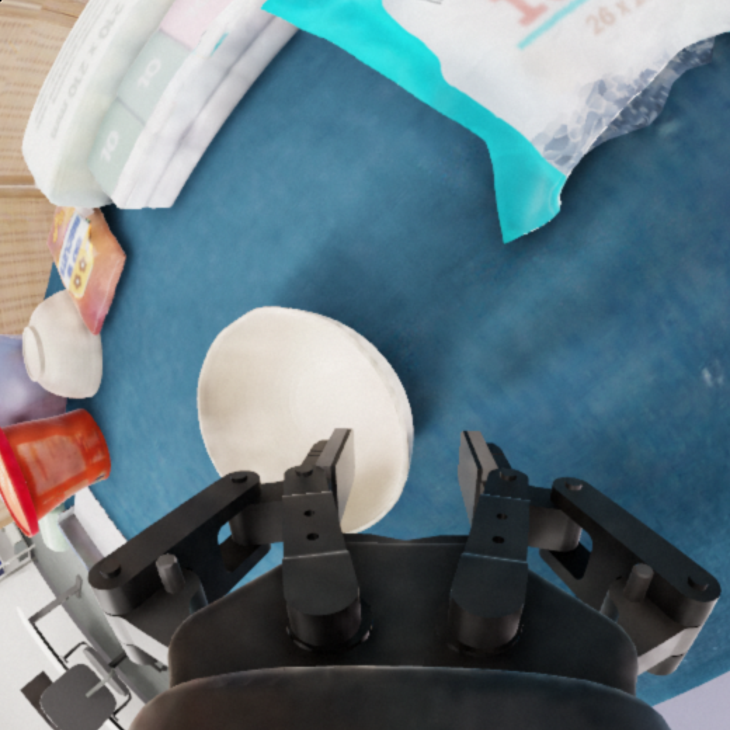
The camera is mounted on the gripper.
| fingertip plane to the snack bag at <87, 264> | 13.0 cm |
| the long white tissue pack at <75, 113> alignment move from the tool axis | 22.2 cm left, 21.1 cm up |
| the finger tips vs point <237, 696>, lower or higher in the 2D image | higher |
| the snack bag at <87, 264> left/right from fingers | 26.6 cm left |
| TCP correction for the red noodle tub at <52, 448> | 33.6 cm left, 5.2 cm down |
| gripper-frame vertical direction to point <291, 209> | up |
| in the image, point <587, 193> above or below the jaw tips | above |
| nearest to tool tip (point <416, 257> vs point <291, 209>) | point <416, 257> |
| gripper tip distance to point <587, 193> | 14.5 cm |
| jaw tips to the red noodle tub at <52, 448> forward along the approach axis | 11.1 cm |
